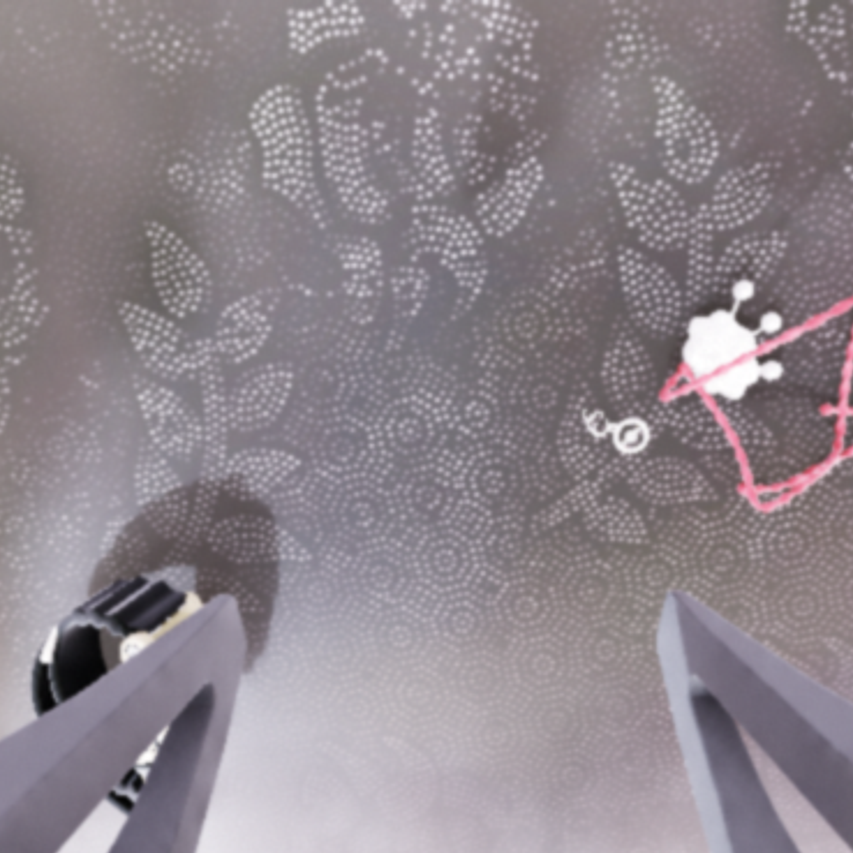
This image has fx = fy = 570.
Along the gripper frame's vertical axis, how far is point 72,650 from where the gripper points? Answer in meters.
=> 0.077 meters down
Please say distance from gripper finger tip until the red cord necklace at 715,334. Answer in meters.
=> 0.132 meters
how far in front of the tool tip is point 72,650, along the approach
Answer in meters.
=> 0.061 meters
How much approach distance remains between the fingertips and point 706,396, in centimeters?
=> 8.9 centimeters
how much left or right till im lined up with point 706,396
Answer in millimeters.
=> 83 millimeters to the right
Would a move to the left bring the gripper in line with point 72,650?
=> yes
